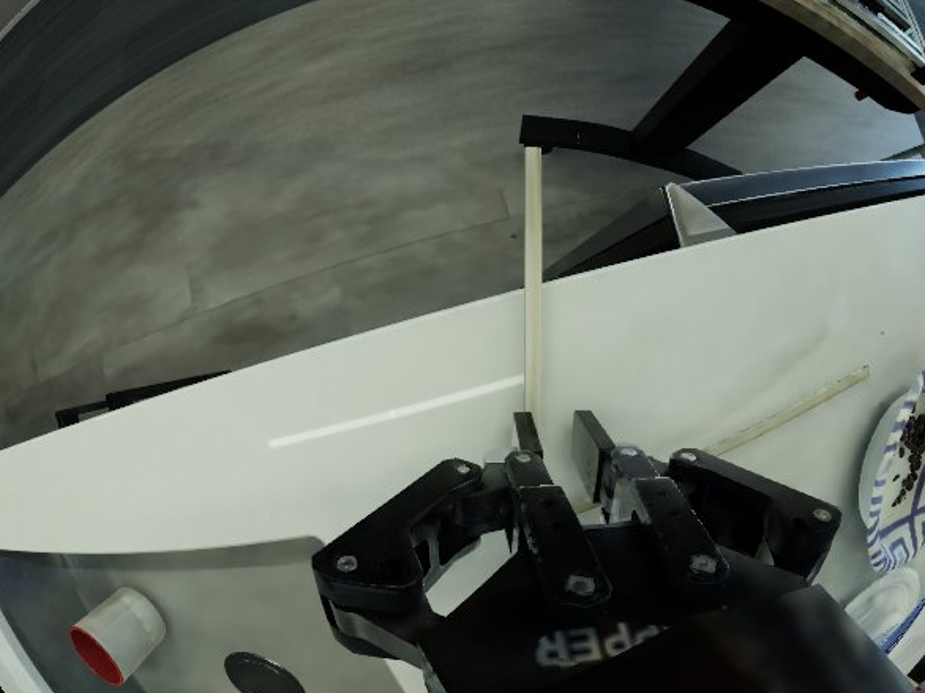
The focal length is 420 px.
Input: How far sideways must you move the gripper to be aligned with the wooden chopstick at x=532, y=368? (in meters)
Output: 0.006 metres to the left
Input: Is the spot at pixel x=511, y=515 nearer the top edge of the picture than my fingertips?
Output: no
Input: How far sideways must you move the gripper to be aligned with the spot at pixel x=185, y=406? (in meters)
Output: 0.176 metres to the left
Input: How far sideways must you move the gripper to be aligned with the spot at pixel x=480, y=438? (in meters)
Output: 0.028 metres to the left
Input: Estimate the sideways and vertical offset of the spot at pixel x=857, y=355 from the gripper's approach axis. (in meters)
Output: 0.207 metres to the right, 0.021 metres up
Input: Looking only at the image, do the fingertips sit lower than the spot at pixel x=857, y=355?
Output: yes
